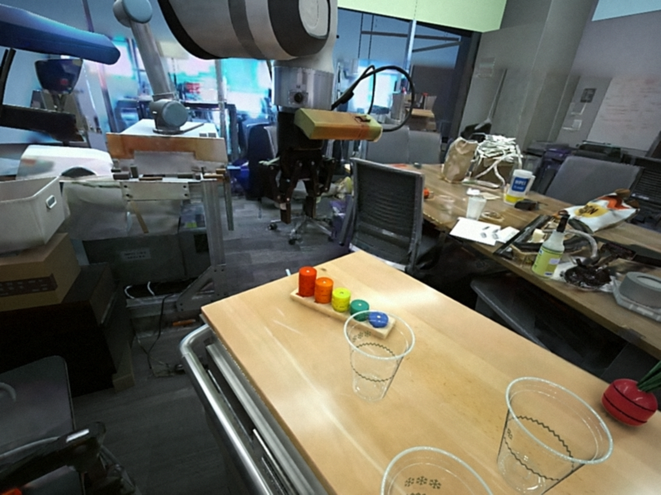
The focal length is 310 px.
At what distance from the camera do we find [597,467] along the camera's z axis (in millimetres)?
380

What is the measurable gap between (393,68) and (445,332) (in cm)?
46.7

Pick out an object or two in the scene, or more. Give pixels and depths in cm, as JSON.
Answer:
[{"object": "clear cup", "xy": [552, 428], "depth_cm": 36.0}, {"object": "red toy radish", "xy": [631, 422], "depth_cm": 42.1}, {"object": "wipes canister", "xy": [518, 180], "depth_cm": 196.7}, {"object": "white cup", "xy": [478, 205], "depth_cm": 162.6}]

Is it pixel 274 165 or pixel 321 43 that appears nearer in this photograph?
pixel 321 43

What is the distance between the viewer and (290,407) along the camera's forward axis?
426 millimetres

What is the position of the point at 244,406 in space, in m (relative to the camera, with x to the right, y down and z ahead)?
(-0.138, 0.254, 0.490)

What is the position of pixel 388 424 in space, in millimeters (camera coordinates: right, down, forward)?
(78, 238, 412)

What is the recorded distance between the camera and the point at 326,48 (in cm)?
40.3

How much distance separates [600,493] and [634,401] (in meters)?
0.14

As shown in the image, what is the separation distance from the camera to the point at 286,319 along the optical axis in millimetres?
588

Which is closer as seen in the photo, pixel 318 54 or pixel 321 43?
pixel 321 43

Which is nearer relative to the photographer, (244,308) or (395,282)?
(244,308)

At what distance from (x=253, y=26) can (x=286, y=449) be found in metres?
0.52

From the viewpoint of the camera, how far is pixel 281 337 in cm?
54.4

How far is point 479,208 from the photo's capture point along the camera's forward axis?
163.4 cm

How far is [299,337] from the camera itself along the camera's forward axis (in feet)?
1.80

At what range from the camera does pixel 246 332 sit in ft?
1.80

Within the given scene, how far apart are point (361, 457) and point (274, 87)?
1.615 feet
